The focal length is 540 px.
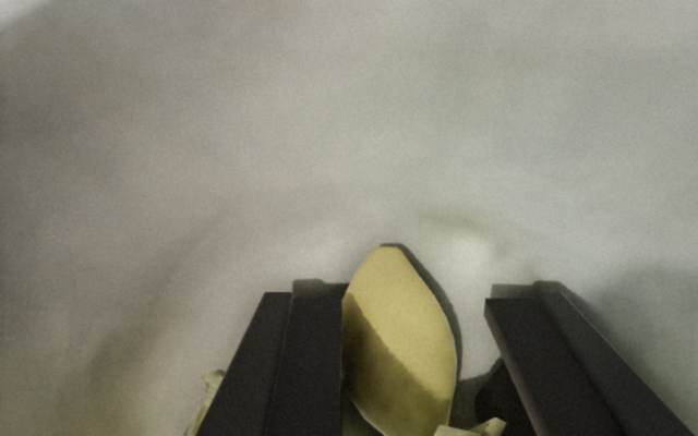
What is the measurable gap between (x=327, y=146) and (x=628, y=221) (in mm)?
45

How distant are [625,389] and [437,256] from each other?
1.57 inches

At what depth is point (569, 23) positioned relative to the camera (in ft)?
0.187

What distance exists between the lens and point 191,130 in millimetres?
63

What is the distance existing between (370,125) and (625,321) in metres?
0.054

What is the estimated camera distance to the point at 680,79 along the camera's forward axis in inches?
2.30

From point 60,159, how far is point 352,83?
3.4 centimetres

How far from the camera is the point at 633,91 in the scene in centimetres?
6.2

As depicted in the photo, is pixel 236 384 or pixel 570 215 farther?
pixel 570 215

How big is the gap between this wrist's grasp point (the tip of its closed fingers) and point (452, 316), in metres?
0.015

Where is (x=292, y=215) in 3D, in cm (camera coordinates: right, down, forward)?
(-0.9, 0.0, 8.6)

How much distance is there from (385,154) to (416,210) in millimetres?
16

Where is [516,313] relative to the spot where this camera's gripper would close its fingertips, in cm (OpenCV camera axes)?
(1.4, -0.9, -0.7)

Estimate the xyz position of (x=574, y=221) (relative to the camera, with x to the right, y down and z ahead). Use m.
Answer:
(0.035, 0.001, 0.083)

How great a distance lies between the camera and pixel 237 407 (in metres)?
0.058

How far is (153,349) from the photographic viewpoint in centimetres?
8.3

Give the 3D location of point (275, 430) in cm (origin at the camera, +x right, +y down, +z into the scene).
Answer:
(-0.8, 2.2, 5.6)

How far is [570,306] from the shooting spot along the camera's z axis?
78mm

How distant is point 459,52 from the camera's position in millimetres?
63

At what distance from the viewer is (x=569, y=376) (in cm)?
6.5

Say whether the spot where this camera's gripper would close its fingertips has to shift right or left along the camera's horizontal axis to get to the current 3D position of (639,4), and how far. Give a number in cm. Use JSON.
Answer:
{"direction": "right", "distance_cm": 1.8}

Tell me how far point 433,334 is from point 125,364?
0.153 ft

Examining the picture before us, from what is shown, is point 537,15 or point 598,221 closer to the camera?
point 537,15
